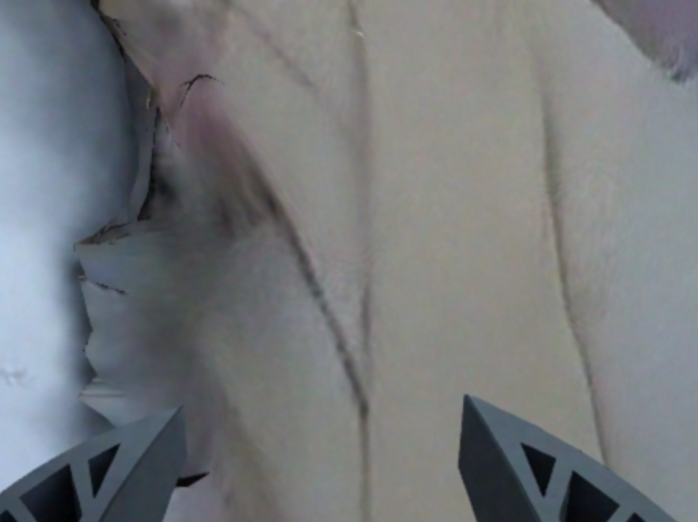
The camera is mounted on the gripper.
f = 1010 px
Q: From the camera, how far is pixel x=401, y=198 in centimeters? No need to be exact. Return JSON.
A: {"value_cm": 28}
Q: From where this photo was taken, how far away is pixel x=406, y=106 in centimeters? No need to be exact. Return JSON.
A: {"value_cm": 29}
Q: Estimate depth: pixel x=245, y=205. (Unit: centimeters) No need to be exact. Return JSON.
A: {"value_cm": 25}
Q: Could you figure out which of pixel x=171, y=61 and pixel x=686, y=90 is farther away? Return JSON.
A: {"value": "pixel x=686, y=90"}
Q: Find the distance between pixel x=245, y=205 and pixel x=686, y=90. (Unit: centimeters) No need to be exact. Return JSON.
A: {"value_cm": 19}
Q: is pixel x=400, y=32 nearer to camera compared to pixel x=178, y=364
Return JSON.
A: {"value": false}
